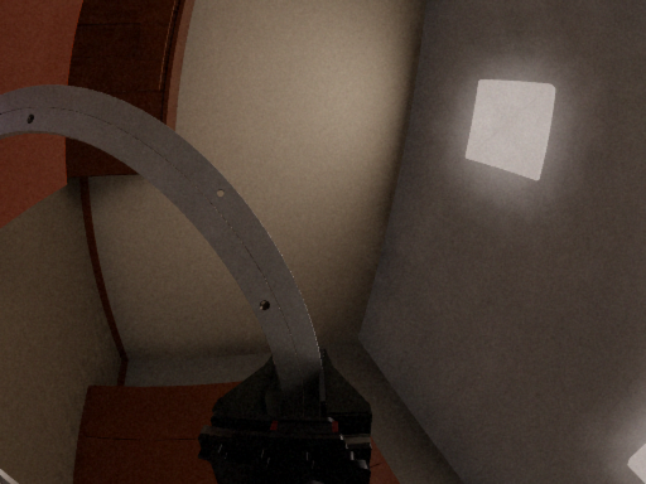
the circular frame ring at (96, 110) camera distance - 4.1in
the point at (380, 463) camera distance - 55.4in
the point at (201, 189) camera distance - 5.1in
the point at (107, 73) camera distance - 22.8in
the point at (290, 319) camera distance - 6.1in
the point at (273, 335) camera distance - 6.0in
